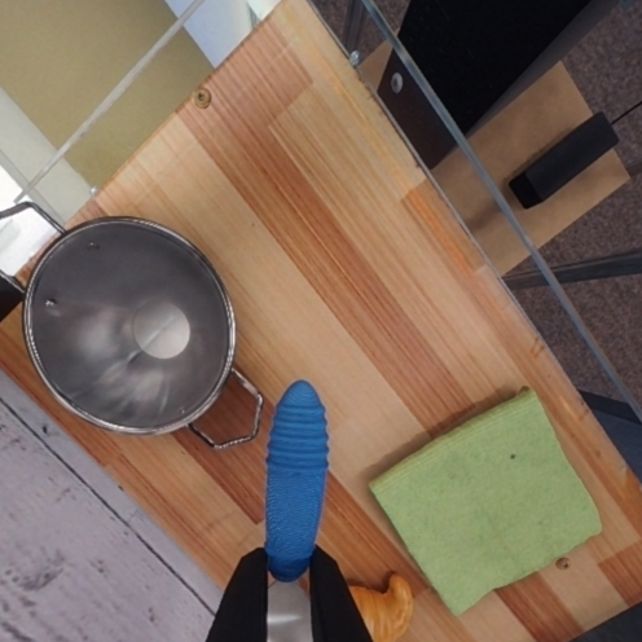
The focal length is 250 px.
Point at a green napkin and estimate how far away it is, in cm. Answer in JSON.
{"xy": [492, 517], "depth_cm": 14.4}
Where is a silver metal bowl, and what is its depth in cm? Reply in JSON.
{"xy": [104, 329], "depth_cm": 13.7}
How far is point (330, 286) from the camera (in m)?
0.14
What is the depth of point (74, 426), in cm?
15.1
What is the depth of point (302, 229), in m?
0.13
